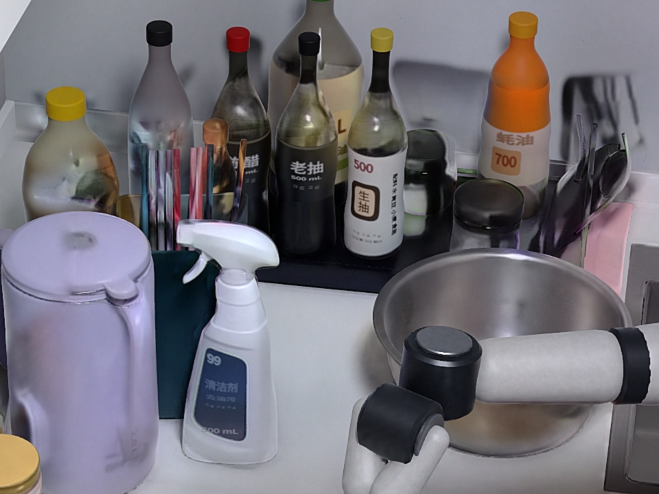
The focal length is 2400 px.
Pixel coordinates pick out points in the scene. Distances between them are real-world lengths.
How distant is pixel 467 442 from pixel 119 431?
0.351 metres

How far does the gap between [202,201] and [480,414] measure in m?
0.350

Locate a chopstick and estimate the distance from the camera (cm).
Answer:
(168, 193), 238.0 cm

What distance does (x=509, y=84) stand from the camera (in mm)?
2602

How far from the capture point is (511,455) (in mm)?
2375

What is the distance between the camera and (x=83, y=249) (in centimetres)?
221.4

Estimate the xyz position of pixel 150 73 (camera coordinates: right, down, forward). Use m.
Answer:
(-0.191, -0.185, 2.560)

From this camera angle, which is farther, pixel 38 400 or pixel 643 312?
pixel 643 312

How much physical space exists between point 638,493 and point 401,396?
0.508 meters

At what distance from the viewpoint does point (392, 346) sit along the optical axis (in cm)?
235.8

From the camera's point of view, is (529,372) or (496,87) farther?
(496,87)

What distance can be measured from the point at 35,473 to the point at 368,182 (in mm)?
547

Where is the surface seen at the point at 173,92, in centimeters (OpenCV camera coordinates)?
(-16.7, -16.5, 256.7)

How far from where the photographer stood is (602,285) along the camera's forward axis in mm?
2456

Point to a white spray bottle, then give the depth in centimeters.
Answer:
(241, 424), 232.8 centimeters

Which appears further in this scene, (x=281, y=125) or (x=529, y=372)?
(x=281, y=125)

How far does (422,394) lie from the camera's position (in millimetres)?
1931

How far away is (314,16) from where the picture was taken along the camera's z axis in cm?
259.6

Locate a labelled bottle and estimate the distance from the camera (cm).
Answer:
(364, 240), 260.1 cm

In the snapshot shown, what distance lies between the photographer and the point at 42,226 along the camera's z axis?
7.362 ft
